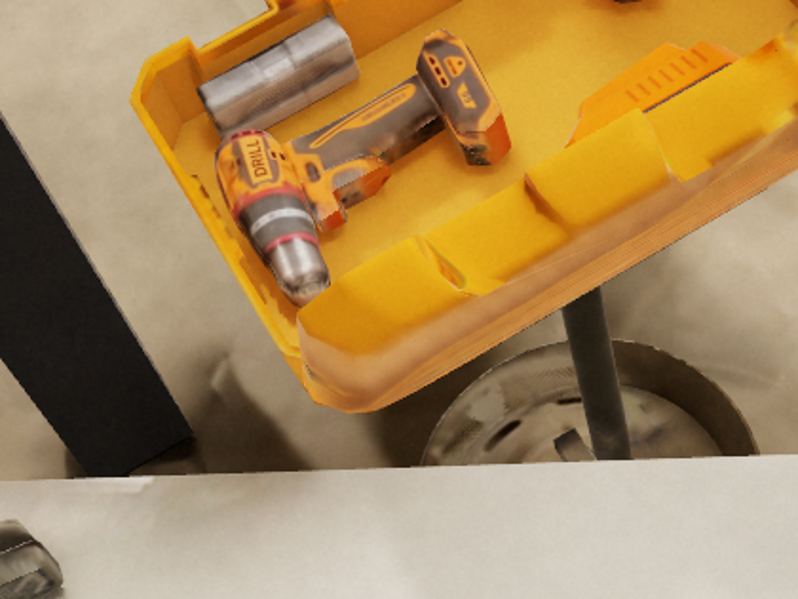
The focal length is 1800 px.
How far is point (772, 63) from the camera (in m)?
0.940
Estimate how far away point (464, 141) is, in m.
1.346
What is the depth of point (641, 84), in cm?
128.3
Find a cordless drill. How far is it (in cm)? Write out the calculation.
Position in the image: (266, 198)
Opposite edges: (243, 236), (483, 76)
Size in pixels = √((483 − 243)² + (236 − 76)²) = 288 px
True size ≈ 21.5 cm
Distance from the camera = focal length × true size / size in pixels = 1800 × 21.5 / 288 = 134.4 cm
